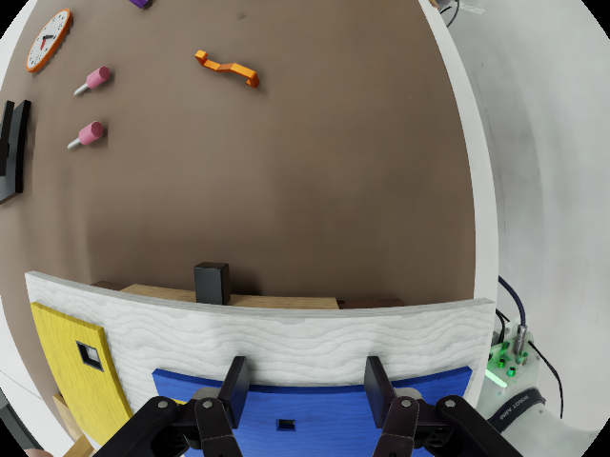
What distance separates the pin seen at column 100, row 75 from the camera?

The camera is 165 mm from the pin seen at column 100, row 75.

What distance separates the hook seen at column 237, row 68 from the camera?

The camera is 167 mm from the hook seen at column 237, row 68.

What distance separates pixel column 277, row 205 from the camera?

The camera is 198 mm from pixel column 277, row 205.

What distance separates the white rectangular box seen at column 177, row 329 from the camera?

The camera is 119 mm from the white rectangular box seen at column 177, row 329.

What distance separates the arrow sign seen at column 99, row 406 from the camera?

The camera is 117 mm from the arrow sign seen at column 99, row 406.

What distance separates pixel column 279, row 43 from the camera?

The camera is 185 mm from pixel column 279, row 43.

